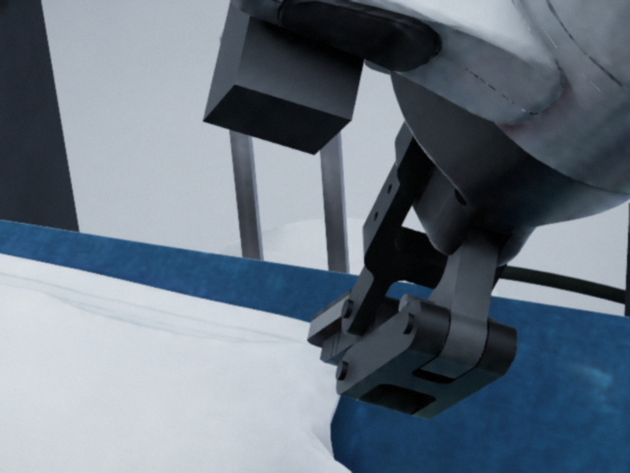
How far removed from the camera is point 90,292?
99.7cm

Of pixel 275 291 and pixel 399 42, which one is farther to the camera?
pixel 275 291

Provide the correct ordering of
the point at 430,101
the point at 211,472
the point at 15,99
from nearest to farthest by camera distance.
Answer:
the point at 430,101
the point at 211,472
the point at 15,99

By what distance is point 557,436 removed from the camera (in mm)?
918

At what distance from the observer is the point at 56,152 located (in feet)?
4.367

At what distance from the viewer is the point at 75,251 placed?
1020mm

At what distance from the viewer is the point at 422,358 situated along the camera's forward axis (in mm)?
521

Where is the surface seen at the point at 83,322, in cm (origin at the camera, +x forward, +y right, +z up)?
(97.2, -10.0, -3.7)

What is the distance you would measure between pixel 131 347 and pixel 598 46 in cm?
56.4

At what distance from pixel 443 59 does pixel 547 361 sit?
519 mm

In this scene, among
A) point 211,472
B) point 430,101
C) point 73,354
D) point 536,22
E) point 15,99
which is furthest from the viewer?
point 15,99

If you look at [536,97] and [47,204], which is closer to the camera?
[536,97]

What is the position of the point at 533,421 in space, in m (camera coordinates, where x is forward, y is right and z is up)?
(0.925, 0.089, -0.075)

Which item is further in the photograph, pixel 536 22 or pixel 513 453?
pixel 513 453

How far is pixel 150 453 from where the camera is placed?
2.986ft

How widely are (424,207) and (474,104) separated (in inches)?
3.47

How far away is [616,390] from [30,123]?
18.51 inches

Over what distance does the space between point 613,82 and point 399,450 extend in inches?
20.02

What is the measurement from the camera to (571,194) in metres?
0.492

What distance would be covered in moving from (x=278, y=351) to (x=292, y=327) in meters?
0.025

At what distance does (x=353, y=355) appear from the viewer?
22.00 inches

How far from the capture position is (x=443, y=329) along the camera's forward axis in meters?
0.515

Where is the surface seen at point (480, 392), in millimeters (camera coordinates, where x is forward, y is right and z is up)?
(939, 69, -65)
